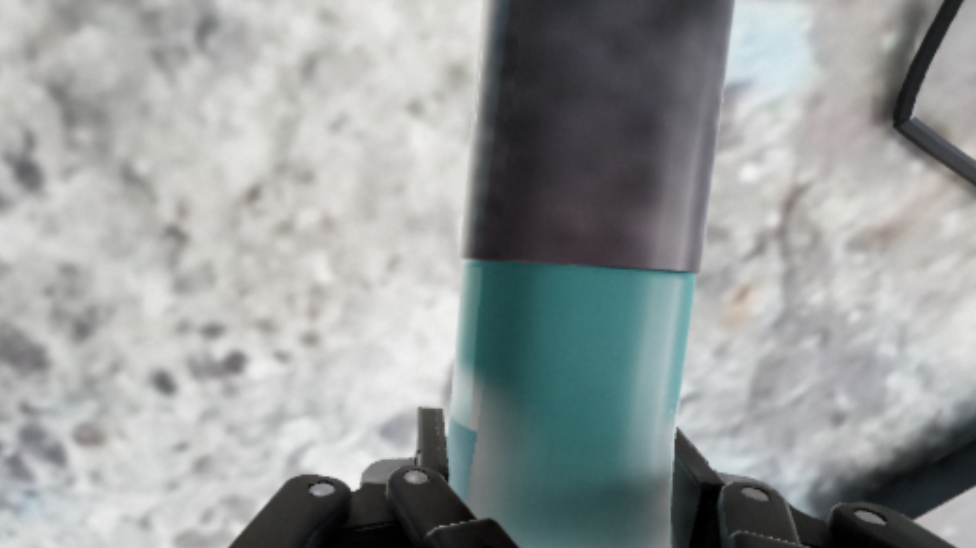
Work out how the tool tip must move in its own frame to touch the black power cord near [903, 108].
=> 14.3 centimeters right, 9.2 centimeters up, 8.8 centimeters forward
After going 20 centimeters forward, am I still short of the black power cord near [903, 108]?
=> no
